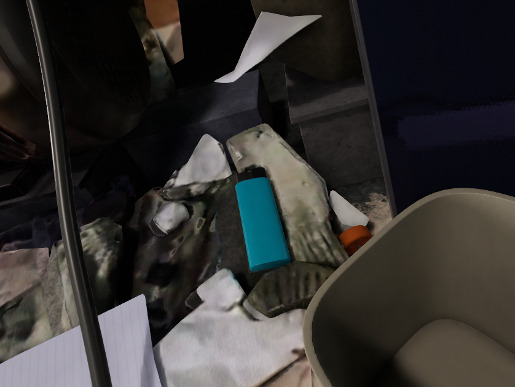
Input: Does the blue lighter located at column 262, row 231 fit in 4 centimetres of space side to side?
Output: yep
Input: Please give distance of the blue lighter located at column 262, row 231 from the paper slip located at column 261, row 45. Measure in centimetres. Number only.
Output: 11.7
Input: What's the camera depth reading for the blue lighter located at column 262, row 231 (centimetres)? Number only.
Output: 19.8
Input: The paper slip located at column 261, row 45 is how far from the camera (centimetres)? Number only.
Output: 19.8
